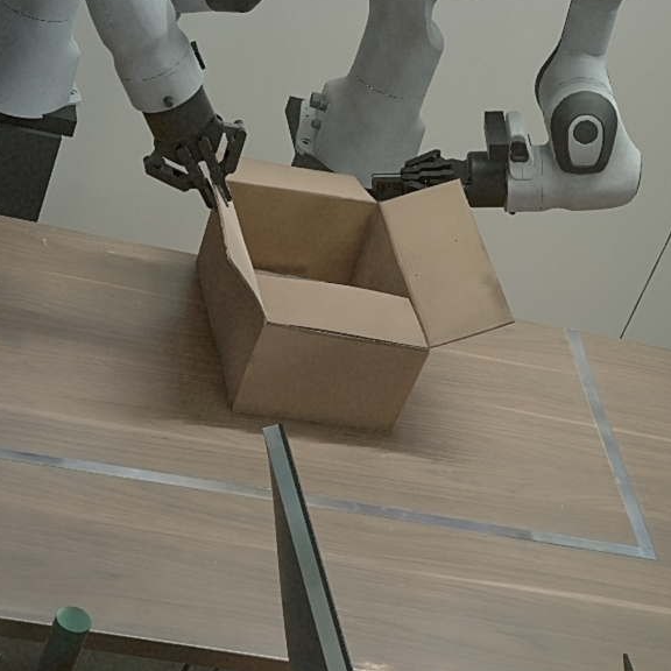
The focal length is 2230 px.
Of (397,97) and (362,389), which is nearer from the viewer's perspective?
(362,389)

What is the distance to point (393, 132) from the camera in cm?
308.6

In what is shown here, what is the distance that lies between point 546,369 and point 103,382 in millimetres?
640

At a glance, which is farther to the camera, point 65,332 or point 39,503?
point 65,332

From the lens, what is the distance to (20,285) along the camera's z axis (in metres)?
2.68

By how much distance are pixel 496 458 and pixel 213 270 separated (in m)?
0.42

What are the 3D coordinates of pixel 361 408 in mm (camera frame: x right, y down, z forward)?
(31, 86, 2649)

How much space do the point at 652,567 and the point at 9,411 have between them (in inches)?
30.44

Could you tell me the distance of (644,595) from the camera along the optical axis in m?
2.58

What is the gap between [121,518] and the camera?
2.39m

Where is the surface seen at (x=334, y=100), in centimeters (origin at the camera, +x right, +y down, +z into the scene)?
(-0.1, -32.6, 310.2)

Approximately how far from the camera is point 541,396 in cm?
285.4

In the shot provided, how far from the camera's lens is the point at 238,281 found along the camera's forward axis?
2664mm

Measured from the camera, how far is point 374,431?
2.67 metres

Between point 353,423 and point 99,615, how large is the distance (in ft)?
1.69

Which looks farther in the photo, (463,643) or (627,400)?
(627,400)

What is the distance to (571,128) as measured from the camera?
9.382 ft
